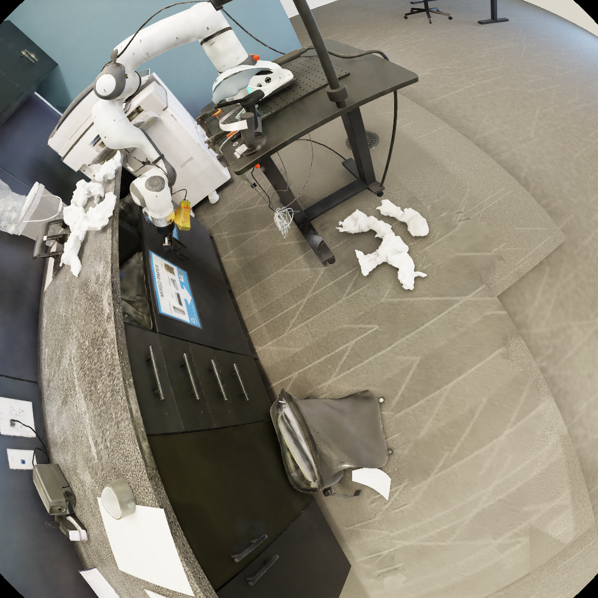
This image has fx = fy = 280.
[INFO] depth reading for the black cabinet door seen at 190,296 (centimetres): 107
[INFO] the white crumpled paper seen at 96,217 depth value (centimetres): 73
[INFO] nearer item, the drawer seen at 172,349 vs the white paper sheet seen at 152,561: white paper sheet
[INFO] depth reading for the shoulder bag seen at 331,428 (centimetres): 104
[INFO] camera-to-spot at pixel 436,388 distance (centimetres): 105
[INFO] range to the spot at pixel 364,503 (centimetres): 99
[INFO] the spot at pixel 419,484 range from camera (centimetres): 94
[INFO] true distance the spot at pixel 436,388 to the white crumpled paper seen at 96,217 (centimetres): 146
